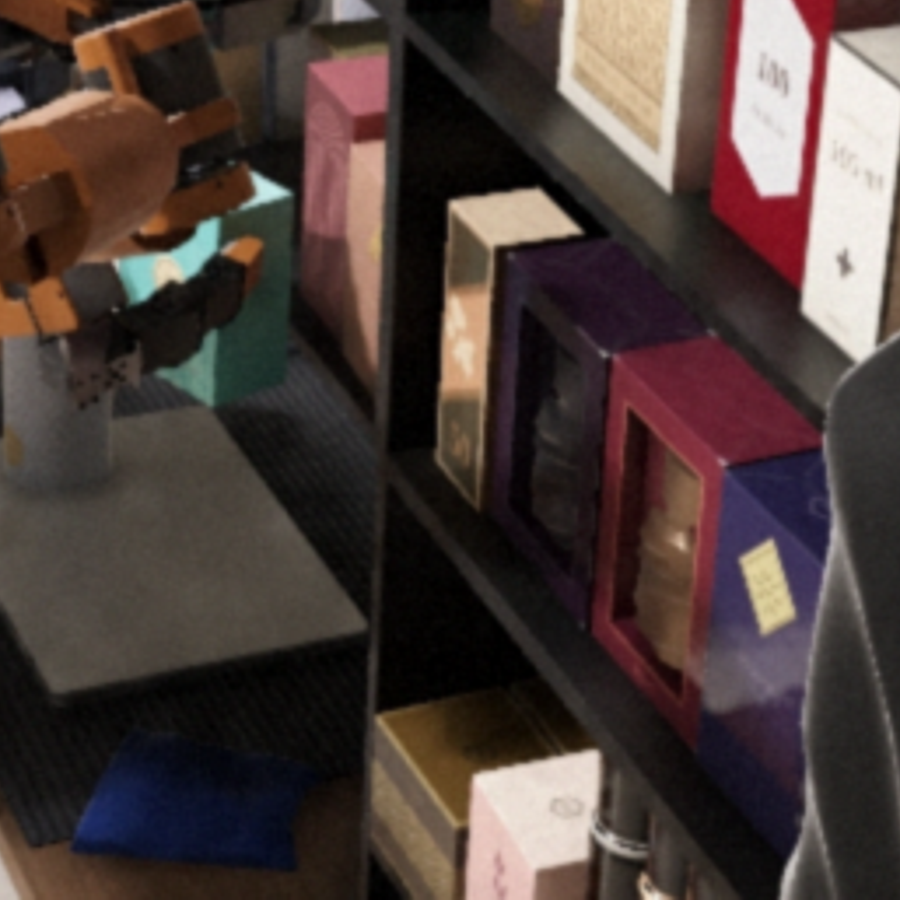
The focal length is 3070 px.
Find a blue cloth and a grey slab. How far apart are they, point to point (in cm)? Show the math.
Blue cloth: pixel (134, 814), depth ≈ 203.2 cm
Grey slab: pixel (208, 534), depth ≈ 234.1 cm
Gap across the image ≈ 15.2 cm
Depth gap = 234.1 - 203.2 = 30.9 cm
Straight-line distance = sqrt(gap across the image^2 + depth gap^2) = sqrt(15.2^2 + 30.9^2) = 34.4 cm
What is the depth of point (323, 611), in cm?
225.7
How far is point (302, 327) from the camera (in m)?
1.962
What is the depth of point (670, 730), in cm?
159.9
